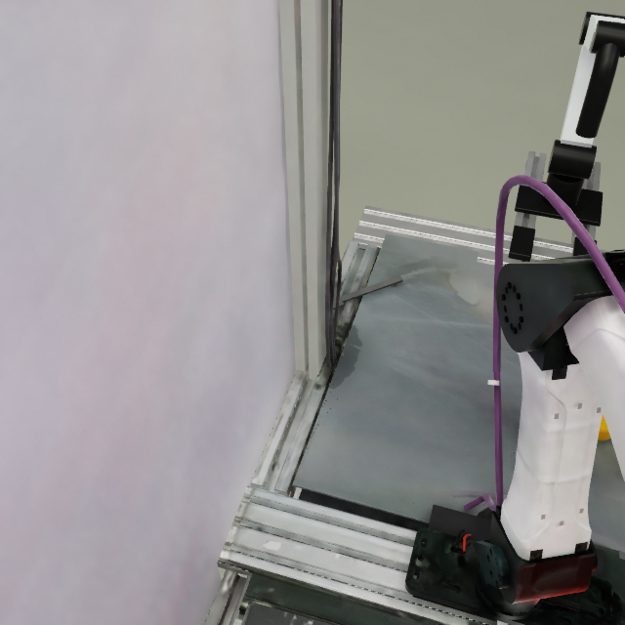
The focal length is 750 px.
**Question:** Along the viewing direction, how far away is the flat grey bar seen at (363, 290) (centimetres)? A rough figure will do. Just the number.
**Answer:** 106

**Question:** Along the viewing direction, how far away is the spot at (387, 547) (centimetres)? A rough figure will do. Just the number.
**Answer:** 81

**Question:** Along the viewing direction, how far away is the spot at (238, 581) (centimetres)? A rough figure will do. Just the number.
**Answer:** 83

